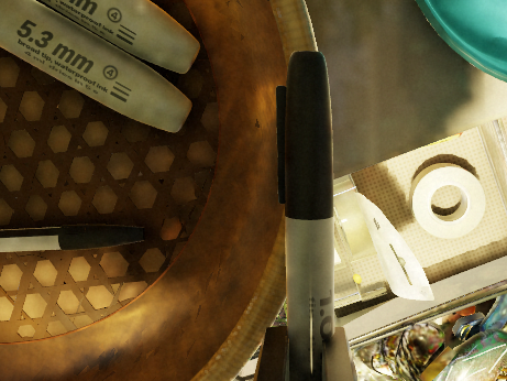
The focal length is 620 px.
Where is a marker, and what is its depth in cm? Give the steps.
Position in the image: (31, 23)
Edges: (58, 79), (86, 29)
Apparent span = sqrt((86 - 58)^2 + (79 - 29)^2) = 57 px
Real span: about 2.0 cm
Distance = focal length * real span / apparent span = 620 * 2.0 / 57 = 21.8 cm
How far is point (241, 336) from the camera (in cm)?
19.3
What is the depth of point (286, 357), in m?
0.14
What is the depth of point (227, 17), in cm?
21.8
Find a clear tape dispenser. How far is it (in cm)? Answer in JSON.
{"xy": [367, 235], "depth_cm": 40.2}
